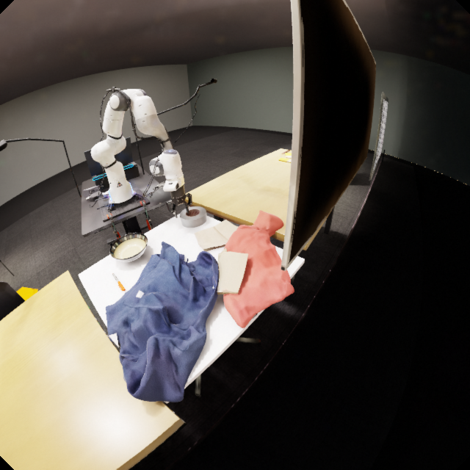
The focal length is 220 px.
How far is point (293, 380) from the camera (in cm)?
108.2
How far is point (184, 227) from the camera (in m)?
1.17
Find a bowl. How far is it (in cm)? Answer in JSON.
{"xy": [135, 248], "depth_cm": 102.3}
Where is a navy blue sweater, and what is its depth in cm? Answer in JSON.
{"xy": [167, 295], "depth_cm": 73.6}
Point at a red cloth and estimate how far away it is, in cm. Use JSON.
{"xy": [263, 261], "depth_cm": 85.2}
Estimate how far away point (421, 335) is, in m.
1.13
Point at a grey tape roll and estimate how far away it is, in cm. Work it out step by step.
Location: (192, 219)
Endpoints: (180, 217), (206, 217)
Size in pixels = 206 − 180 = 26 px
Physical size ≈ 14.5 cm
Depth = focal length × physical size ÷ size in pixels = 220 × 14.5 ÷ 26 = 122.7 cm
